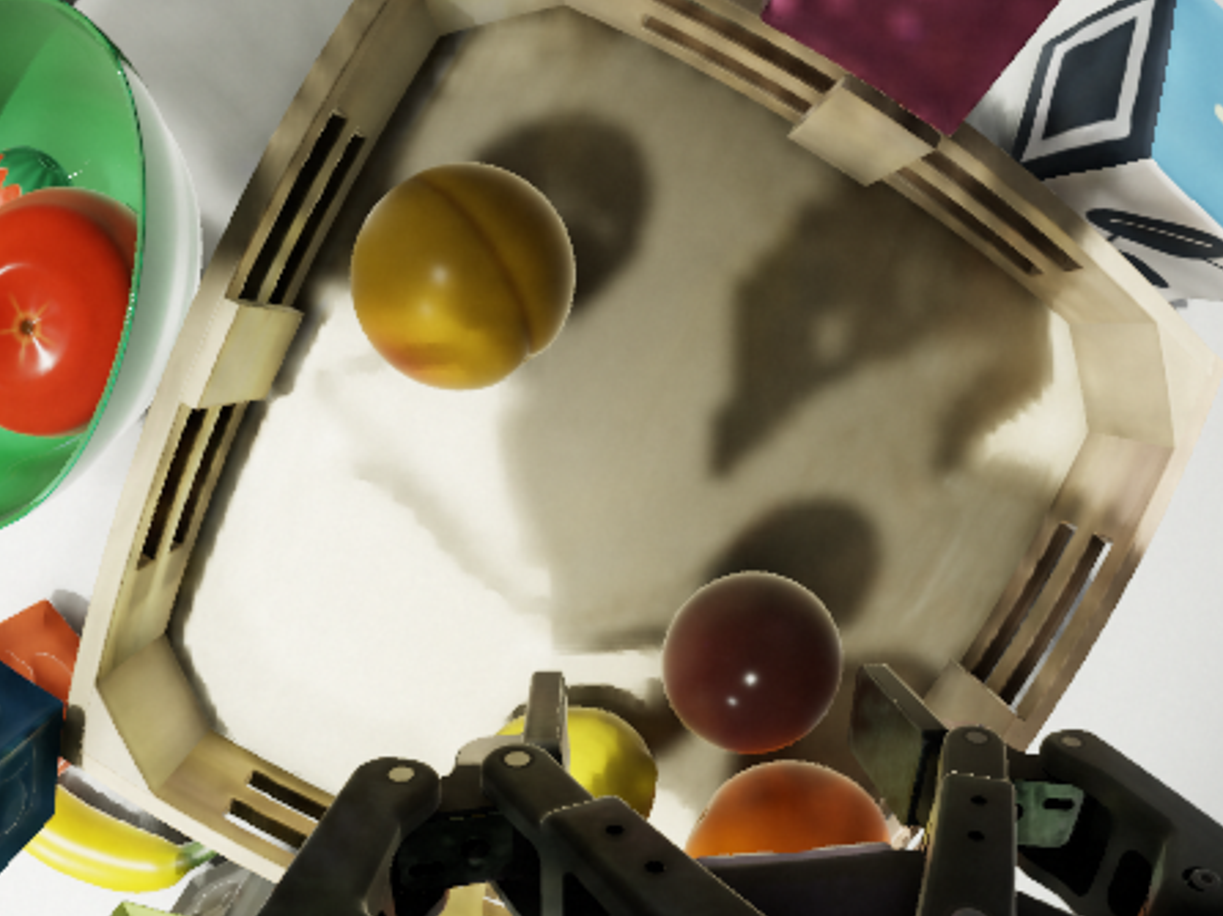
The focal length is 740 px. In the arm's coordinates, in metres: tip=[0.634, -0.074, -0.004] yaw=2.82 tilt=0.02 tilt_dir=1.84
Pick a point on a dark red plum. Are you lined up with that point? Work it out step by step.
Dark red plum: at (758, 632)
Where the gripper would land: (684, 635)
Offset right in the image: about 0.018 m
Offset up in the image: about 0.005 m
Image right, in the arm's axes = (cos(yaw), sin(yaw)) = (cos(2.82), sin(2.82)) = (-0.949, 0.316)
Image up, in the arm's axes = (-sin(yaw), cos(yaw)) = (-0.316, -0.949)
Move = offset right * image right + offset up * image up = 0.018 * (-0.949, 0.316) + 0.005 * (-0.316, -0.949) = (-0.019, 0.001) m
New position = tip + move = (0.634, -0.074) + (-0.019, 0.001) = (0.615, -0.073) m
Distance to move = sqrt((-0.019)^2 + 0.001^2) = 0.019 m
Lined up (within 0.02 m)? 0.019 < 0.02, so yes
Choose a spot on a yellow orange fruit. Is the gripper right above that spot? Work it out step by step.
Yellow orange fruit: at (467, 281)
Where the gripper would land: (684, 635)
Offset right in the image: about -0.055 m
Offset up in the image: about 0.093 m
Image right, in the arm's axes = (cos(yaw), sin(yaw)) = (cos(2.82), sin(2.82)) = (-0.949, 0.316)
Image up, in the arm's axes = (-sin(yaw), cos(yaw)) = (-0.316, -0.949)
Move = offset right * image right + offset up * image up = -0.055 * (-0.949, 0.316) + 0.093 * (-0.316, -0.949) = (0.023, -0.106) m
New position = tip + move = (0.634, -0.074) + (0.023, -0.106) = (0.657, -0.180) m
Distance to move = sqrt(0.023^2 + (-0.106)^2) = 0.108 m
Lined up (within 0.02 m)? 0.108 >= 0.02, so no
